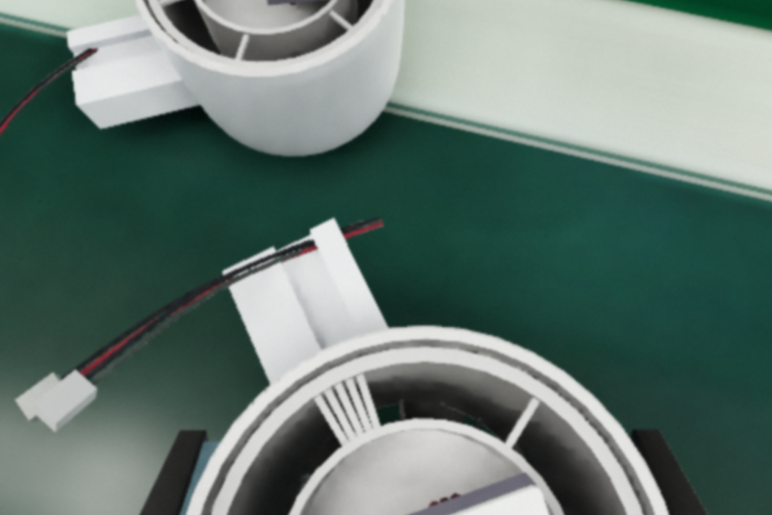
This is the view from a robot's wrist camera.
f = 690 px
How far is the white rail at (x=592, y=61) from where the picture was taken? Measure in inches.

8.1

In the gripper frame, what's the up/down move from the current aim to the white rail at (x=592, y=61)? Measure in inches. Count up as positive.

1.7

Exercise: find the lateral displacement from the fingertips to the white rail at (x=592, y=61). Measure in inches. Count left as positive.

-2.2

